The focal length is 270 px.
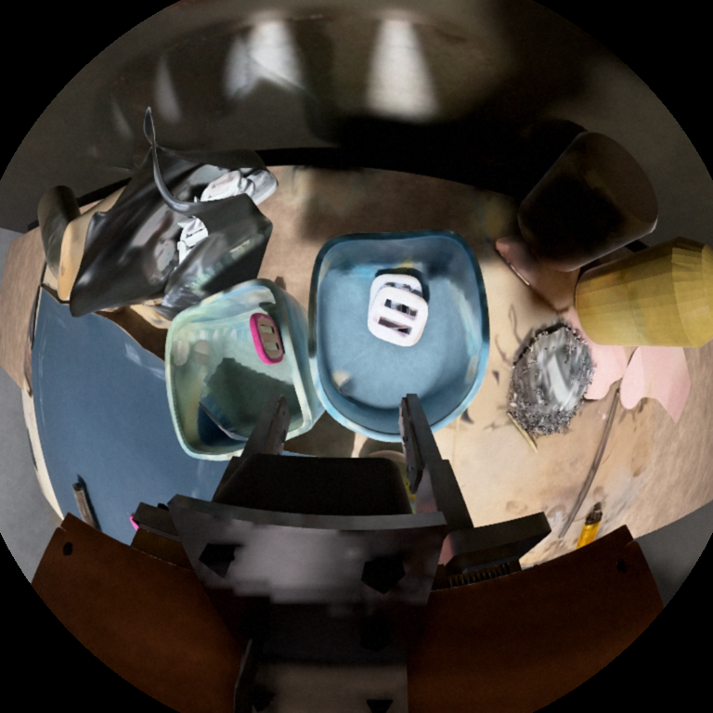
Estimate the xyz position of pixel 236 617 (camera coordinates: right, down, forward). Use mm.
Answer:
(-16, 35, 22)

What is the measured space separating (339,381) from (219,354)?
4.13 inches

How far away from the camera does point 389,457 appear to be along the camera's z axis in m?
0.20

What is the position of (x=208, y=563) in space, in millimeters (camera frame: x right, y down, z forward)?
(-14, 20, 19)

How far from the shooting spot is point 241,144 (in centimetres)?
27.8

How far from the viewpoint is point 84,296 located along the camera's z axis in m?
0.13

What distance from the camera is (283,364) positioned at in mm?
216

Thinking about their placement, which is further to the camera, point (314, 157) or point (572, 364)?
point (314, 157)

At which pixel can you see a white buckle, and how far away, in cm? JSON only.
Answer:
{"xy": [423, 310], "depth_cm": 18.7}

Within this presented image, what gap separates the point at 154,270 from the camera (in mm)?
179

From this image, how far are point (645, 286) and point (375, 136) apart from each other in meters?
0.31

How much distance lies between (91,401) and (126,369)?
0.362 feet

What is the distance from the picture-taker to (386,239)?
0.482ft

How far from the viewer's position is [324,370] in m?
0.19

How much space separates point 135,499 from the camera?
0.25m

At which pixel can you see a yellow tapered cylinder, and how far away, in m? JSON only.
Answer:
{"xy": [621, 315], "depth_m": 0.132}

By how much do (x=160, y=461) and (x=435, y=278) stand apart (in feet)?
1.08

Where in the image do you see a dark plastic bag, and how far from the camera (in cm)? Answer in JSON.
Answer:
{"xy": [129, 235], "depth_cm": 15.0}

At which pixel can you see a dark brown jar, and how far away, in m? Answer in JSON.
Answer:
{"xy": [607, 186], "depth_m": 0.087}

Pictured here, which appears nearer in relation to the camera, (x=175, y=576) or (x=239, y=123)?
(x=175, y=576)

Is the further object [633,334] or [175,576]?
[633,334]
